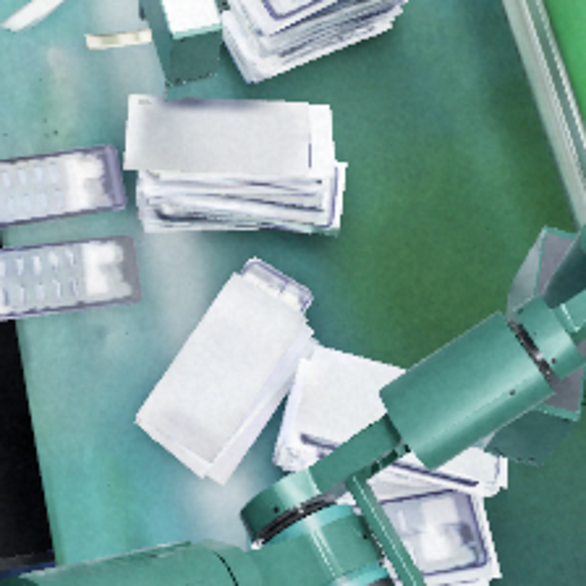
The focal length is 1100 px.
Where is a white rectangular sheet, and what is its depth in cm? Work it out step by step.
Location: (226, 385)
Opposite edges: (174, 439), (268, 293)
Size in pixels = sqrt((268 - 174)**2 + (439 - 293)**2) = 174 px
Real size ~ 17.7 cm
Distance = focal length * real size / size in pixels = 1100 * 17.7 / 174 = 111.9 cm
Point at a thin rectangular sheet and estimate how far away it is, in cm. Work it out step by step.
Location: (234, 147)
Opposite edges: (125, 131), (308, 140)
Size in pixels = sqrt((308 - 125)**2 + (140 - 131)**2) = 183 px
Real size ~ 18.2 cm
Distance = focal length * real size / size in pixels = 1100 * 18.2 / 183 = 109.4 cm
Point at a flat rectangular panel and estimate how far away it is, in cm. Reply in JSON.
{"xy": [9, 192], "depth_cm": 114.4}
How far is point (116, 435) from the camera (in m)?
1.081
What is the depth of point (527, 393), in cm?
63.7
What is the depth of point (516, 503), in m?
1.115
